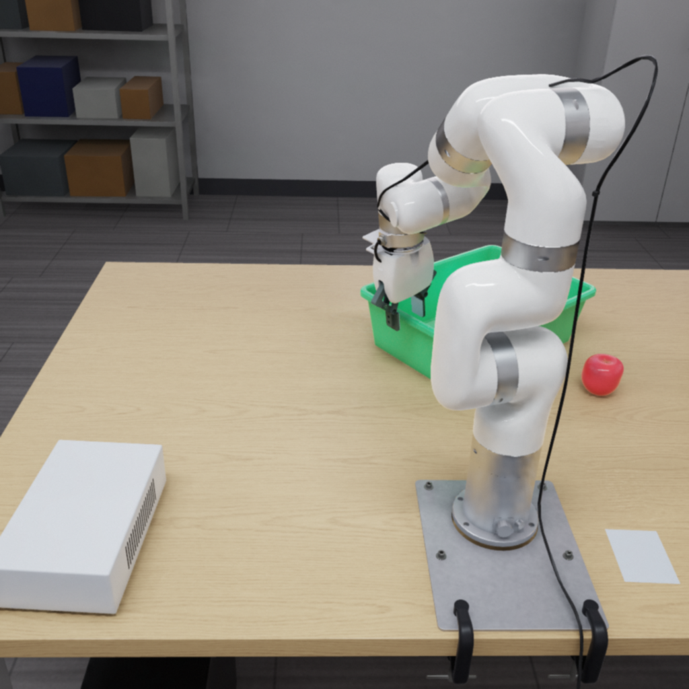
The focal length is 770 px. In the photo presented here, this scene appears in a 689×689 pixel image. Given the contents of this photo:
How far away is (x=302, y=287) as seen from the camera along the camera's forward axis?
1.827 m

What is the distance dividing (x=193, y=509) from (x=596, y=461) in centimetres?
66.0

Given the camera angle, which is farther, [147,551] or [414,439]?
[414,439]

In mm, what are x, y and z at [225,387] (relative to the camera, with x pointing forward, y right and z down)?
(1444, -223, 82)

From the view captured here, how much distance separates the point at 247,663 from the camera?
5.854ft

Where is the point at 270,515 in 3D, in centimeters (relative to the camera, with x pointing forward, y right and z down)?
(114.7, -11.1, 25.6)

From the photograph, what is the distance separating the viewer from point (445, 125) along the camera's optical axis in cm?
103.4

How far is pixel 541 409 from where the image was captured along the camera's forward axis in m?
0.996

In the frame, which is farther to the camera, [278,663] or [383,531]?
[278,663]

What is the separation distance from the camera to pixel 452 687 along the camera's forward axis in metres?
1.742

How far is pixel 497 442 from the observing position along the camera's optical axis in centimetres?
102.2

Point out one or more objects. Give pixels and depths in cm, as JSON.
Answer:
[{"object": "control box", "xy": [87, 505], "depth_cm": 104.5}, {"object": "red fruit", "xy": [602, 370], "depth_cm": 141.2}]

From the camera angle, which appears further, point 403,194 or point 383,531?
point 403,194

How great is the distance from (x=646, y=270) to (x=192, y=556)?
141.6 cm

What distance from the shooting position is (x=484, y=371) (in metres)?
0.942

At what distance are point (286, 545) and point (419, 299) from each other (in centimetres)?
55.3

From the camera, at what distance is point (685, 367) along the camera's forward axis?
5.091ft

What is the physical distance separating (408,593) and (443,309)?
387 millimetres
